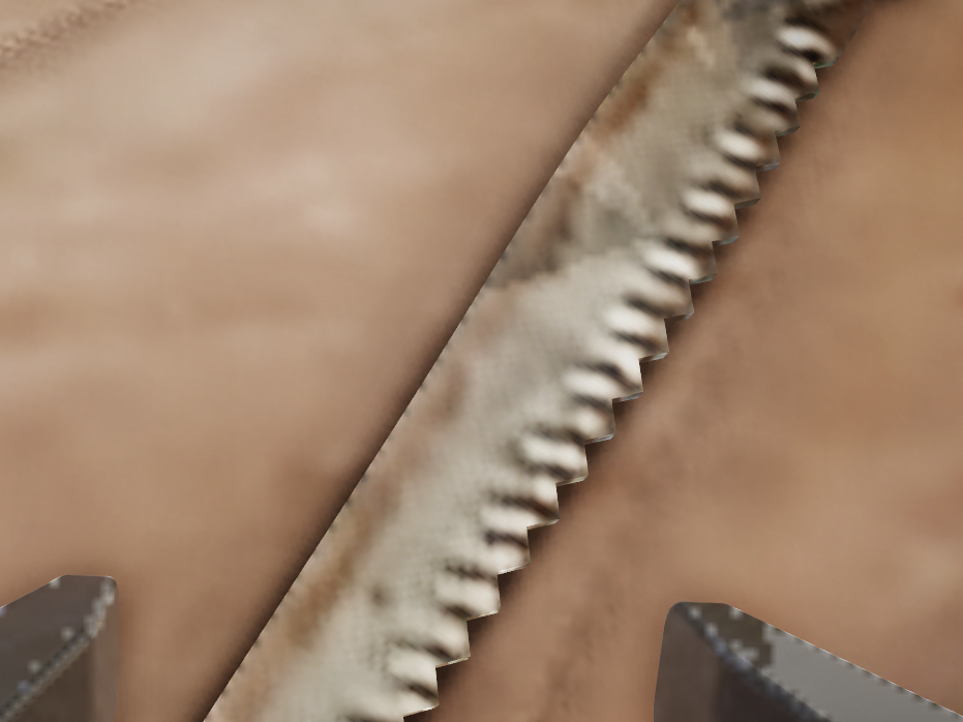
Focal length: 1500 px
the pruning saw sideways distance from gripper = 1.4 cm to the right
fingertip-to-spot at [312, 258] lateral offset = 0.5 cm to the left
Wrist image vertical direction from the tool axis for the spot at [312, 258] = up
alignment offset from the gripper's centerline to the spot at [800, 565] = 4.4 cm to the right, then 1.0 cm down
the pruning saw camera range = 14.6 cm
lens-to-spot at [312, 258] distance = 15.9 cm
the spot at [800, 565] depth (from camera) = 15.4 cm
